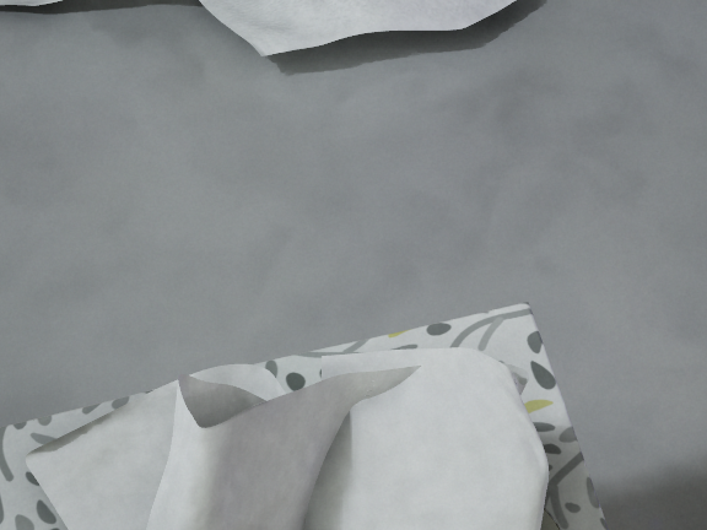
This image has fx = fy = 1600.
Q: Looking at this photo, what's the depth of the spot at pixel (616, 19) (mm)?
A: 551
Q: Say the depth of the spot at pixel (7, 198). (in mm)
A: 527
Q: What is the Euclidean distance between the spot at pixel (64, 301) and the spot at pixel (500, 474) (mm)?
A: 268
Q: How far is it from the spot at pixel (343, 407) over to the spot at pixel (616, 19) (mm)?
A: 331
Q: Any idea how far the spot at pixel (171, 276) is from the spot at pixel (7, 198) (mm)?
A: 69
